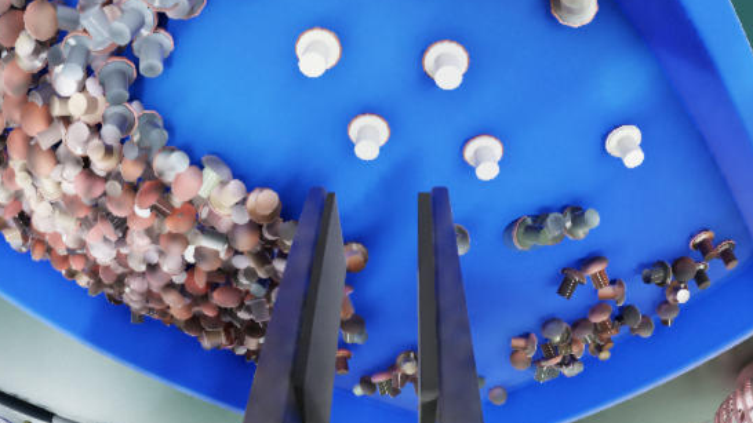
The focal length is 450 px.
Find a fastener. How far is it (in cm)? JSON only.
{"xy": [371, 137], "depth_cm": 12.4}
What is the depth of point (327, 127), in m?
0.134
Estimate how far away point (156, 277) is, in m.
0.161
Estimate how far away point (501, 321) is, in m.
0.207
